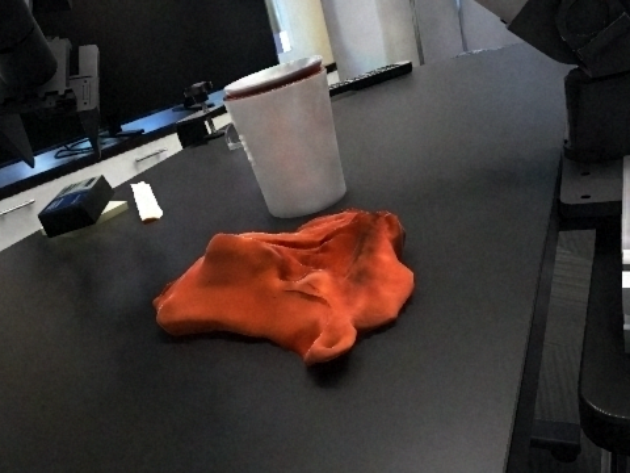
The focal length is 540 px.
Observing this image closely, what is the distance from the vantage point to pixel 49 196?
184.1 cm

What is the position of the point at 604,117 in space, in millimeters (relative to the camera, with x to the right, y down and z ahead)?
(202, -83, 386)

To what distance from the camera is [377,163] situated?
0.543 m

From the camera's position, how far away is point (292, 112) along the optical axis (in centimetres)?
42.1

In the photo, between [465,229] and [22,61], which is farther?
[22,61]

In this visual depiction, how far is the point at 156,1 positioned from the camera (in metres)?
2.193

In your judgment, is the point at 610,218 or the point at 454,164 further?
the point at 454,164

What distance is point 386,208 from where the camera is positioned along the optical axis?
0.430m

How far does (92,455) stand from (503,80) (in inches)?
26.25

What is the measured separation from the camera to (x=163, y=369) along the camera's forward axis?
0.300m

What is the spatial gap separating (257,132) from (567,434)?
1.009 metres

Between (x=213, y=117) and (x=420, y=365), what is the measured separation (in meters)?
2.131

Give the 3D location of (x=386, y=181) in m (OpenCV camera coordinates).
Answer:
(0.064, -0.049, 0.486)

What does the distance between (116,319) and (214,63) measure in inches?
88.34

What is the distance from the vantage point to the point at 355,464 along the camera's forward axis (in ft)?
0.674

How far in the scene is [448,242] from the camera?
35.0 cm

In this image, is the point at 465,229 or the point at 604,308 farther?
the point at 465,229

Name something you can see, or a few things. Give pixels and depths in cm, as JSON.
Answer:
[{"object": "orange crumpled cloth", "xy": [303, 313], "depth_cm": 29.0}, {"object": "whiteboard eraser", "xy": [87, 210], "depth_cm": 58.7}, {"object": "long white strip", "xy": [145, 200], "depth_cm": 64.1}, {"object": "white mug", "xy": [272, 130], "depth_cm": 42.7}]
